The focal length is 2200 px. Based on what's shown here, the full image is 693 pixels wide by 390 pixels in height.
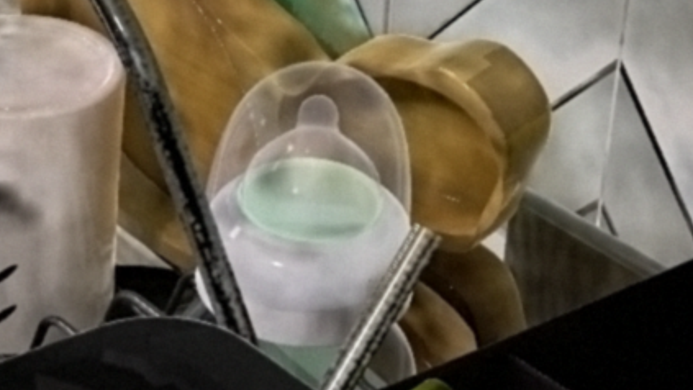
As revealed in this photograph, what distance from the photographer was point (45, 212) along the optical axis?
2.465 ft

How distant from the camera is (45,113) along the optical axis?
2.407 ft

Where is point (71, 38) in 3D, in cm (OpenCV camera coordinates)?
(-9.9, -5.7, 79.1)

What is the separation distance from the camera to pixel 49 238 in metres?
0.757

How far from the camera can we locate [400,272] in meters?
0.542

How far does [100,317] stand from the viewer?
0.795m

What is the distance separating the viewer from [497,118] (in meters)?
0.638

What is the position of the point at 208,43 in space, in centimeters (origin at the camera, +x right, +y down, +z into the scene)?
(-4.7, -5.2, 75.4)

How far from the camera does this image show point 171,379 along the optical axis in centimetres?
40.3

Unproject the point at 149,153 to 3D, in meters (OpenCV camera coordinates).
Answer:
(-0.073, -0.016, 0.820)

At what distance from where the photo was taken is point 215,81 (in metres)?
0.763

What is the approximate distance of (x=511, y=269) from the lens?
77.7cm
